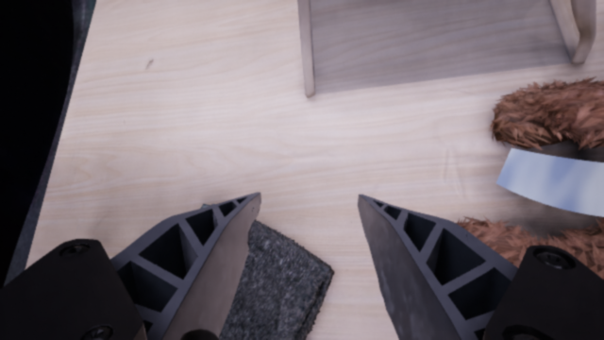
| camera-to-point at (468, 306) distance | 6 centimetres |
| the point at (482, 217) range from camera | 26 centimetres |
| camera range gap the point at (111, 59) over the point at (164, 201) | 8 centimetres |
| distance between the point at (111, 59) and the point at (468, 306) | 49 centimetres |
